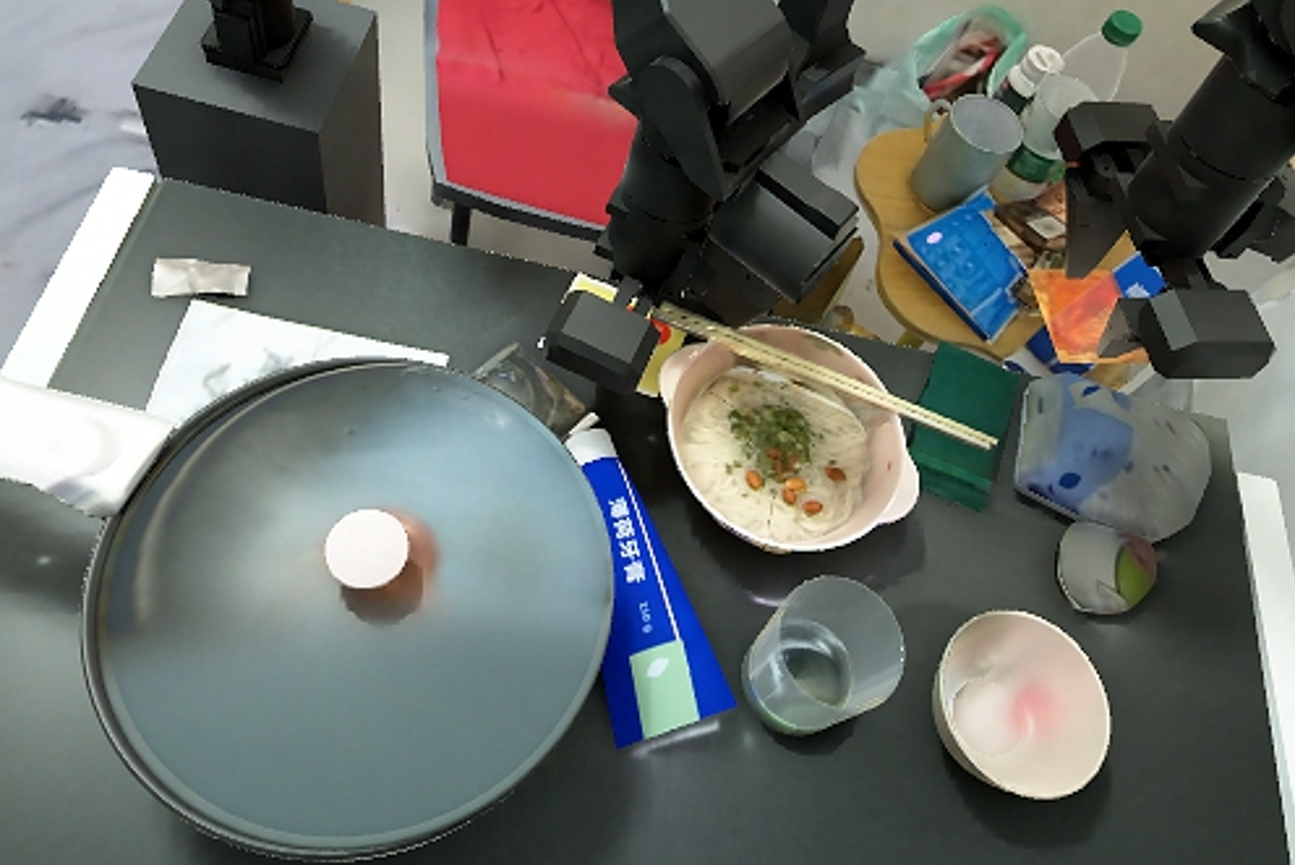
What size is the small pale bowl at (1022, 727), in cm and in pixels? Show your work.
True size ≈ 10.7 cm
Edge pixels: (939, 663), (1106, 747)
Size in pixels = √((1106 - 939)² + (747 - 663)²) = 187 px
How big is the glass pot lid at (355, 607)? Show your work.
True size ≈ 23.8 cm
Edge pixels: (96, 607), (612, 607)
Size in pixels = 612 - 96 = 516 px
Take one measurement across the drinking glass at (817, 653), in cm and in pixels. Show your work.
True size ≈ 7.0 cm
Edge pixels: (788, 594), (850, 718)
Size in pixels = √((850 - 788)² + (718 - 594)²) = 139 px
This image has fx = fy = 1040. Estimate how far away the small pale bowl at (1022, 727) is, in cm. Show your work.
Depth = focal length × true size / size in pixels = 1040 × 10.7 / 187 = 59.5 cm
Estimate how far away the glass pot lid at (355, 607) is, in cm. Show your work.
Depth = focal length × true size / size in pixels = 1040 × 23.8 / 516 = 48.0 cm
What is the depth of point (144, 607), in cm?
47.5
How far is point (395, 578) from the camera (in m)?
0.492
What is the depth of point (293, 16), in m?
0.794
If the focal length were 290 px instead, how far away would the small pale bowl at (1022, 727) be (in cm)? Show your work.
Depth = focal length × true size / size in pixels = 290 × 10.7 / 187 = 16.6 cm
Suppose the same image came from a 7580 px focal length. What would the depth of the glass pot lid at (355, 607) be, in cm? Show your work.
Depth = focal length × true size / size in pixels = 7580 × 23.8 / 516 = 349.6 cm
